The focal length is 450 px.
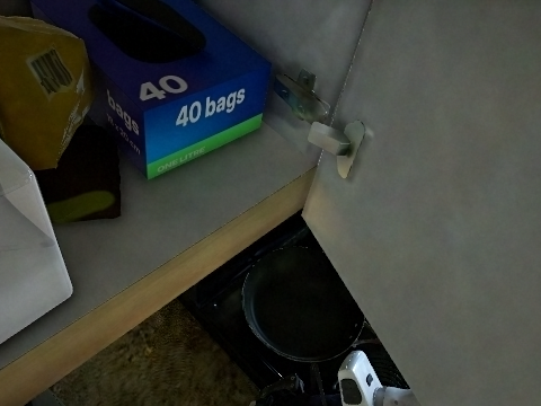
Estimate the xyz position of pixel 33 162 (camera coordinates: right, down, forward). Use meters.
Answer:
(-0.165, -0.028, 0.329)

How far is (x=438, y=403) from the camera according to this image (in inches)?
14.19

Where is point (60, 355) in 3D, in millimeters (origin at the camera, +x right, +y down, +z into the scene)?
(-150, 109, 335)

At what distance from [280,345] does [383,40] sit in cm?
75.1

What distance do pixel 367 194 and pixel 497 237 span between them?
127 millimetres

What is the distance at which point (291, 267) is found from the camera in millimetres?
1063

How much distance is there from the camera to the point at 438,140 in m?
0.291

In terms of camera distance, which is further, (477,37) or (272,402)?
(272,402)

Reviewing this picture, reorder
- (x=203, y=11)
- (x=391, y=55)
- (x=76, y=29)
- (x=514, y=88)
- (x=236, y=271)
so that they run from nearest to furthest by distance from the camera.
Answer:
1. (x=514, y=88)
2. (x=391, y=55)
3. (x=76, y=29)
4. (x=203, y=11)
5. (x=236, y=271)

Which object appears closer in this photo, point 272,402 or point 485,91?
point 485,91

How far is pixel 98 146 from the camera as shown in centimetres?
41.4

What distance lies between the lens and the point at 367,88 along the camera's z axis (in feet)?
1.126

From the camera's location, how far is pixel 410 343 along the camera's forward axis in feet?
1.230

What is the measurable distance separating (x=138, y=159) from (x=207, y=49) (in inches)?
4.68

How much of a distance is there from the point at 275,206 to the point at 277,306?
0.593m

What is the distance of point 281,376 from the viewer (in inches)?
36.31

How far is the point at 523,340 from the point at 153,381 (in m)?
0.816

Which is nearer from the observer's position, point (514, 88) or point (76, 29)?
point (514, 88)

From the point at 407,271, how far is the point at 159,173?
0.232m

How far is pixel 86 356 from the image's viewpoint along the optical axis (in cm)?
36.5

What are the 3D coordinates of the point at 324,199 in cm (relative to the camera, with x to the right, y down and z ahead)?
(5.4, -0.4, 44.6)

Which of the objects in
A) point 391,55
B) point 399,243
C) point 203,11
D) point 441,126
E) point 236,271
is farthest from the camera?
point 236,271

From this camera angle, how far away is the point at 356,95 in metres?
0.358
